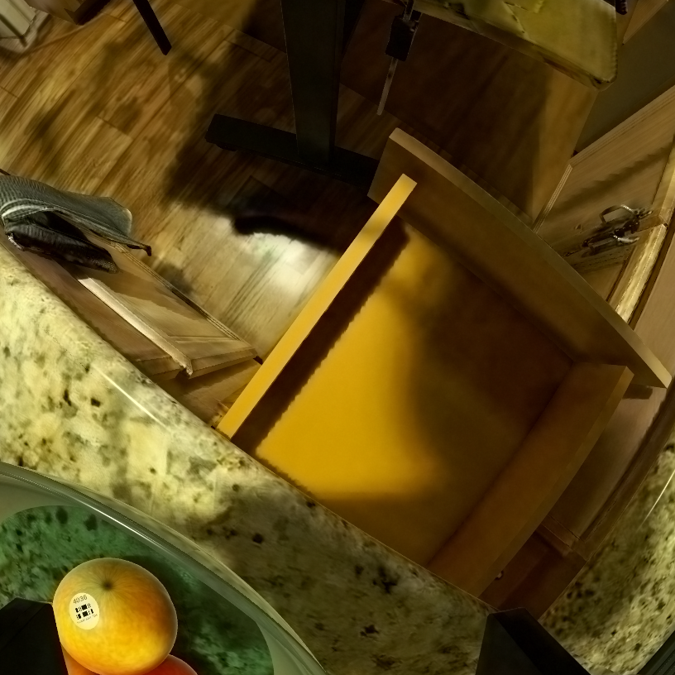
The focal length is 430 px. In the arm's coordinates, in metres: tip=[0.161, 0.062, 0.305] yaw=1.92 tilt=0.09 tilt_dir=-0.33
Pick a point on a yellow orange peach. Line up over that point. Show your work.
Yellow orange peach: pixel (115, 636)
Spot straight below the gripper: (302, 405)
Error right in the image ≈ -0.079 m
Error up in the image ≈ -0.076 m
Image right, in the arm's axes = (cos(yaw), sin(yaw)) = (cos(1.92), sin(1.92)) = (-0.342, 0.940)
Image up, in the arm's axes = (-sin(yaw), cos(yaw)) = (-0.940, -0.342)
Move = error right · image right + error up · image up = -0.079 · (-0.342, 0.940) + (-0.076) · (-0.940, -0.342) = (0.098, -0.048) m
Goal = tip + move = (0.161, 0.062) + (0.098, -0.048) = (0.259, 0.014) m
Distance to move = √(0.098² + (-0.048)²) = 0.109 m
Lined up to begin with (within 0.02 m)? 0.109 ≥ 0.02, so no
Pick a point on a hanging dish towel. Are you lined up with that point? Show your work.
Hanging dish towel: pixel (66, 243)
Spot straight below the gripper: (302, 405)
Error right in the image ≈ -0.249 m
Error up in the image ≈ 0.161 m
Image right, in the arm's axes = (cos(yaw), sin(yaw)) = (cos(1.92), sin(1.92)) = (-0.342, 0.940)
Image up, in the arm's axes = (-sin(yaw), cos(yaw)) = (-0.940, -0.342)
Move = error right · image right + error up · image up = -0.249 · (-0.342, 0.940) + 0.161 · (-0.940, -0.342) = (-0.066, -0.289) m
Goal = tip + move = (0.161, 0.062) + (-0.066, -0.289) = (0.095, -0.227) m
Distance to move = √((-0.066)² + (-0.289)²) = 0.296 m
Lined up (within 0.02 m)? 0.296 ≥ 0.02, so no
